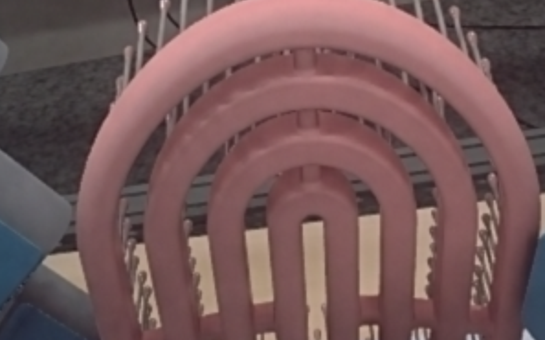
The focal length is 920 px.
Out of the spot at pixel <292, 322> and the spot at pixel <88, 184>, closest to the camera is the spot at pixel <88, 184>.
Relative to the camera, the spot at pixel <397, 331> sits at a depth of 16.3 cm.
The camera is separated from the spot at pixel <411, 19> by 13.3 cm.
The spot at pixel <270, 294> is at a depth of 54.6 cm.
Of the pair the spot at pixel <382, 26> and the spot at pixel <52, 306>, the one farther out is the spot at pixel <52, 306>.
